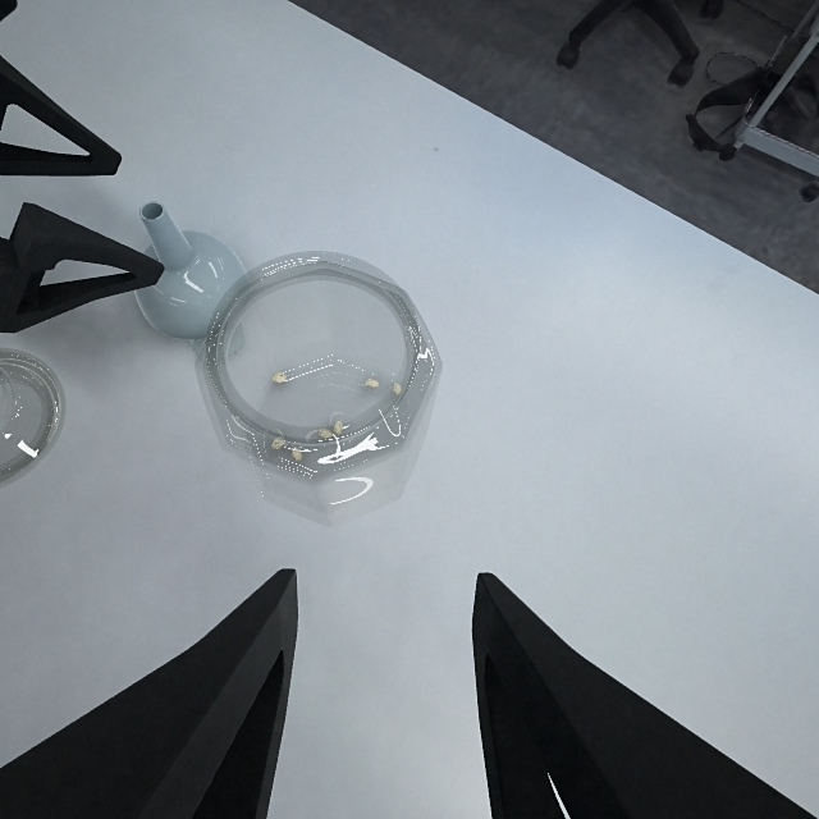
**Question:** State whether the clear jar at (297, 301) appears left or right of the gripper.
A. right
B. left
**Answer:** B

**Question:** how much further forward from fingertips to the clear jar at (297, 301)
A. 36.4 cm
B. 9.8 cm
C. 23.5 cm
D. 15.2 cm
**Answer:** C

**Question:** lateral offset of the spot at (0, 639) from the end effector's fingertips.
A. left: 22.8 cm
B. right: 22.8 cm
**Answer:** A

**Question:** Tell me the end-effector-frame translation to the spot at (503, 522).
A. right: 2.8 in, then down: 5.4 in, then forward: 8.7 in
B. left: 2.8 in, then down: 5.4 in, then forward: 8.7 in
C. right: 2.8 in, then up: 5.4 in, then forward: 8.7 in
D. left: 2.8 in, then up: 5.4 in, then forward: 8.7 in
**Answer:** A

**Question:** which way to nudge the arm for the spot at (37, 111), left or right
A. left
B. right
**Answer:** A

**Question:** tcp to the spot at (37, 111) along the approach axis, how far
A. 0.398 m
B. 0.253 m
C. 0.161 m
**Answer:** B

